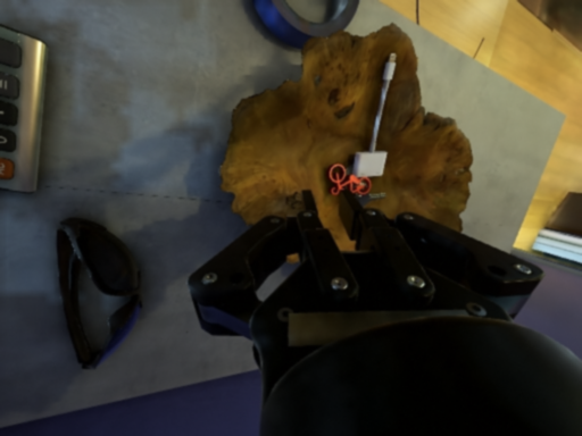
Prompt: Give me the depth of the point at <377, 151>.
Response: 25.4cm

Prompt: whats closer to the camera the white adapter @ <375, 168> or the black sunglasses @ <116, 270>
Response: the black sunglasses

Prompt: What's the camera depth reading for the point at <499, 82>?
Response: 33.3cm

Prompt: How far is the point at <363, 192> from where the picture was taken?
Response: 25.7cm

Prompt: Now determine: the point at <293, 316> or the point at <22, 366>, which is farther from the camera?
Response: the point at <22, 366>

Prompt: Which sits in front relative to the camera, the point at <61, 118> or the point at <359, 95>?
Response: the point at <61, 118>

Prompt: I'd like to know the distance between the point at <363, 192> and the white adapter @ <375, 168>.
Response: 3.0cm

